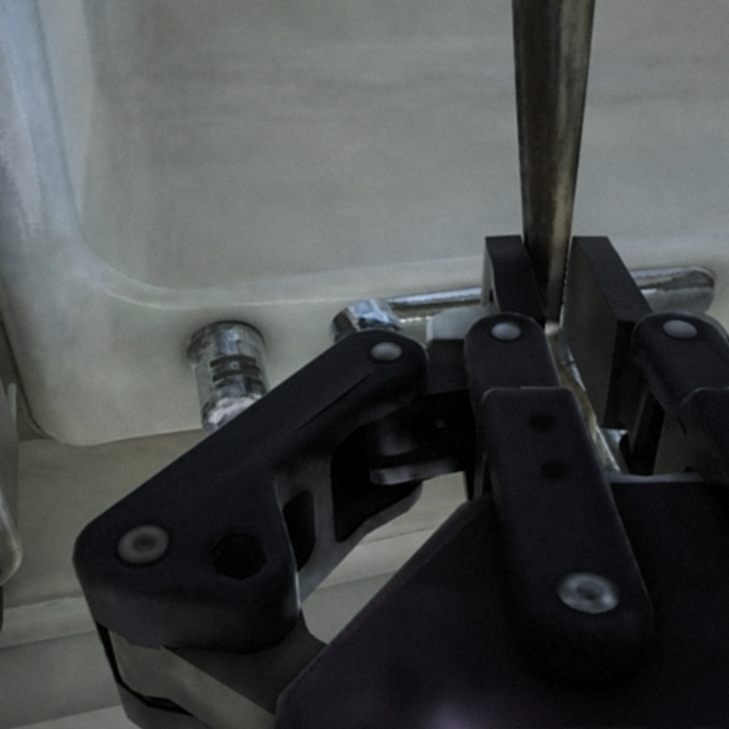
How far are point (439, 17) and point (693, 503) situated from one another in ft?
1.788

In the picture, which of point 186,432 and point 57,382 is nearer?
point 57,382

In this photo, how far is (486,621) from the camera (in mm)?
83

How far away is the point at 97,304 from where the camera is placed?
0.445 metres

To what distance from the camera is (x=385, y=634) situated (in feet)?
0.267

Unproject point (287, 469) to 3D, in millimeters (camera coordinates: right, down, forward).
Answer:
(-9, 13, 103)

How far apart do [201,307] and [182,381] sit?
6.4 cm

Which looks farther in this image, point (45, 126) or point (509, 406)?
point (45, 126)

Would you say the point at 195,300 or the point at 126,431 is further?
the point at 126,431

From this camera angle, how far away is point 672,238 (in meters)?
0.544

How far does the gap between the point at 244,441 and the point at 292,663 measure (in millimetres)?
29

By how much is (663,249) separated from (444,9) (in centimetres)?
21.9

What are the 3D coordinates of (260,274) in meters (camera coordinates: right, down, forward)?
(-0.059, -0.051, 0.479)

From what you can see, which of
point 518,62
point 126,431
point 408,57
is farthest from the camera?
point 408,57

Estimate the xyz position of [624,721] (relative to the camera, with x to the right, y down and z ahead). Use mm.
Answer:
(22, 31, 73)

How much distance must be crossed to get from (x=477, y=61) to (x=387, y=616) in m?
0.581

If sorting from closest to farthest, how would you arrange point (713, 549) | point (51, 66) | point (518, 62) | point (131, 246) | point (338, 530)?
1. point (713, 549)
2. point (338, 530)
3. point (518, 62)
4. point (51, 66)
5. point (131, 246)

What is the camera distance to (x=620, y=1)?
0.606 meters

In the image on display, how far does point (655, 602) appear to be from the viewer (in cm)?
8.4

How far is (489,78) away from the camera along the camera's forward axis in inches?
24.05

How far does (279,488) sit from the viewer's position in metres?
0.102

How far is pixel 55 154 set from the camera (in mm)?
375

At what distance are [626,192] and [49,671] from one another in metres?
0.473
